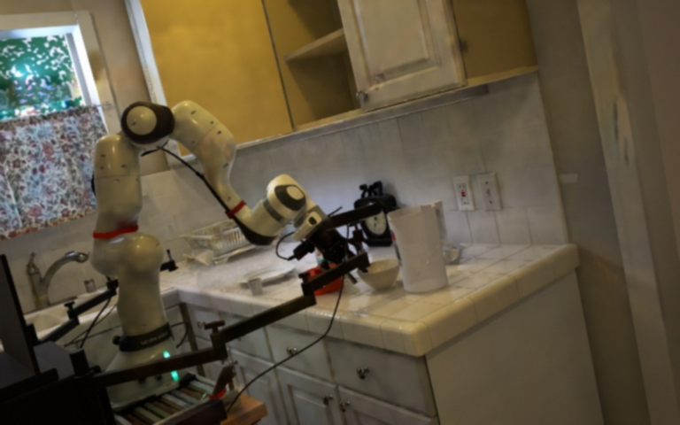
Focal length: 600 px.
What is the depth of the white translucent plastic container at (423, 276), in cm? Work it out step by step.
True span ≈ 23.3 cm
Edge pixels: (413, 206), (432, 290)
Span in pixels = √((432 - 413)² + (290 - 206)²) = 86 px
Distance = focal length · true span / span in pixels = 600 · 23.3 / 86 = 162.6 cm
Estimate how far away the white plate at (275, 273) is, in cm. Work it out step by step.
True span ≈ 20.3 cm
Edge pixels: (237, 282), (294, 267)
Span in pixels = √((294 - 237)² + (282 - 267)²) = 59 px
Distance = focal length · true span / span in pixels = 600 · 20.3 / 59 = 206.4 cm
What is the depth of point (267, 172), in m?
2.807
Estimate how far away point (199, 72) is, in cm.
185.0
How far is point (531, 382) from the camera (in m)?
1.499
